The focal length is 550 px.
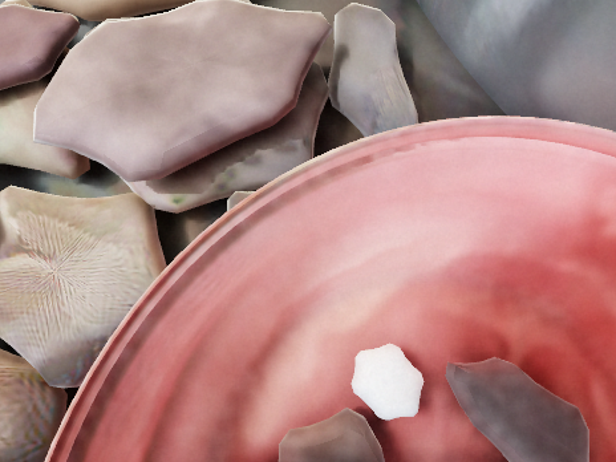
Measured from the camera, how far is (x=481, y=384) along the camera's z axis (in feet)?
0.367

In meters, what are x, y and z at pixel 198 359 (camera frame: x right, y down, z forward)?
(-0.020, 0.023, 0.101)

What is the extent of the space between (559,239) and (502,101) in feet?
0.124

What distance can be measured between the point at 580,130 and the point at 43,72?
9.7cm

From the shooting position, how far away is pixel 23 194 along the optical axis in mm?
105

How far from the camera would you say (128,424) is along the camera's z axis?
0.282 ft

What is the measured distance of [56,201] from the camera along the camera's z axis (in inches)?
4.19

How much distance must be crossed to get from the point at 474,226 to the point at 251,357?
0.053 meters

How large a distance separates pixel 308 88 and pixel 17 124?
5.9 cm

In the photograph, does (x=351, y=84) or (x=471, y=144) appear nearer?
(x=471, y=144)

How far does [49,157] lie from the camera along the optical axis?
0.347 ft

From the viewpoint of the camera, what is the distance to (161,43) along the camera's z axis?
98 mm

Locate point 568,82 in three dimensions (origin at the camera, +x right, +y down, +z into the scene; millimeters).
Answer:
(49, -28, 103)

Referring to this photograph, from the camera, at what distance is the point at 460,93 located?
0.137 meters

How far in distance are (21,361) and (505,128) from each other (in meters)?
0.095

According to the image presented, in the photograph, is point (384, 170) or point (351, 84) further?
point (351, 84)

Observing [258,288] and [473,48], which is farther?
[473,48]

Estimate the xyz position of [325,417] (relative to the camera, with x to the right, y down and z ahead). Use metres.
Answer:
(0.003, 0.038, 0.116)

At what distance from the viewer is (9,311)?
0.098 m

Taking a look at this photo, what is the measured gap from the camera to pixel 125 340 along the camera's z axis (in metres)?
0.075

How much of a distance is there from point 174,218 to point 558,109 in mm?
84
